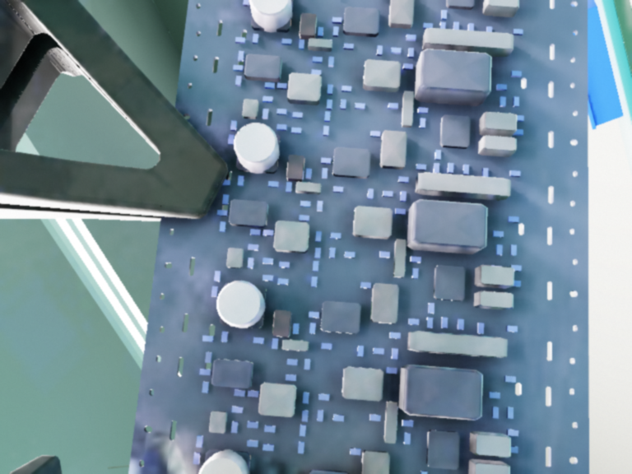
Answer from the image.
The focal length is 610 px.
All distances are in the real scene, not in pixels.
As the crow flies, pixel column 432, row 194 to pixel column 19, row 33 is 107mm.
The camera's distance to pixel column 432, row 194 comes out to 149mm.
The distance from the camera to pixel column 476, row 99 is 150mm.
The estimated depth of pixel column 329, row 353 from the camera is 143mm.
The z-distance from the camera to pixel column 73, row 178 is 140mm.
